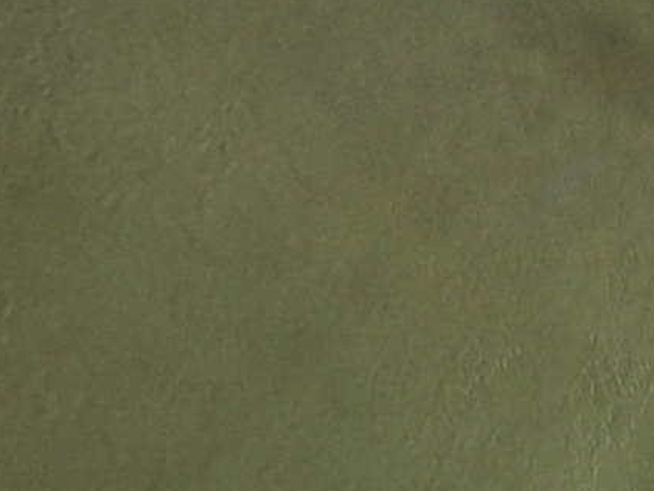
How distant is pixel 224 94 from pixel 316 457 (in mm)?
148

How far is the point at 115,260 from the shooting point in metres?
0.27

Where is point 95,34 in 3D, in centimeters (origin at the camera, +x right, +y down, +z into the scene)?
(-8.9, -8.1, 29.1)

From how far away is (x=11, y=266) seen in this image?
258 millimetres

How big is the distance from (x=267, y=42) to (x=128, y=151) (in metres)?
0.08

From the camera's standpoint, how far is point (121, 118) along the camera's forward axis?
0.939 ft

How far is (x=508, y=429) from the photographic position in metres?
0.32

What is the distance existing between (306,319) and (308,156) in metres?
0.07

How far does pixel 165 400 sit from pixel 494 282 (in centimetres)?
15.3

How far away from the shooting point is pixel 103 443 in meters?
0.25

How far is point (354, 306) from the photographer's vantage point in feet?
0.99

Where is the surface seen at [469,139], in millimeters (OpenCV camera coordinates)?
(68, -51, 349)

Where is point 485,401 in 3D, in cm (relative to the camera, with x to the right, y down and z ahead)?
(6.7, 6.6, 31.4)

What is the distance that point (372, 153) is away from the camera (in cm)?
32.6

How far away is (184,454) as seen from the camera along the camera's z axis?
26.3 centimetres

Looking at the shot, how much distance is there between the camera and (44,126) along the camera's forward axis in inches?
10.80
